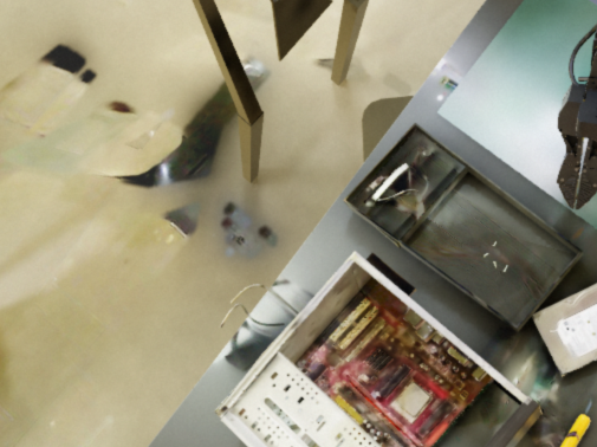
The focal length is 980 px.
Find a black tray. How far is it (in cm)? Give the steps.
Pixel: (426, 200)
Edges: (378, 162), (549, 293)
Span in the image = sqrt((549 - 378)^2 + (293 - 162)^2) = 215 px
Actual span ≈ 33.5 cm
Depth = focal length * actual span / span in the image = 980 * 33.5 / 215 = 152.7 cm
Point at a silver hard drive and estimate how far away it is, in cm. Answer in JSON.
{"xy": [576, 335], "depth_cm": 144.5}
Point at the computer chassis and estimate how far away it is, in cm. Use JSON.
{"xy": [378, 390], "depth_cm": 148.8}
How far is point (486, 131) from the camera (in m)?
1.588
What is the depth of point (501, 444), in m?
1.287
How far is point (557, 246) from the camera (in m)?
1.503
